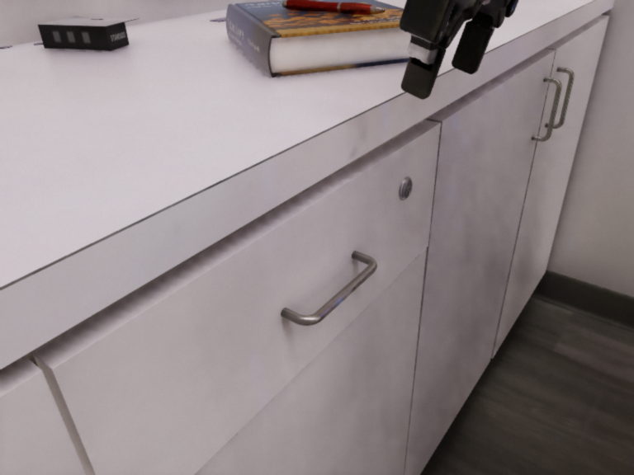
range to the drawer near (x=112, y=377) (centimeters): 28
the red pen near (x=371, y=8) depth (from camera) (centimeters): 57
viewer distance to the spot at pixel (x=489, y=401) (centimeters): 124
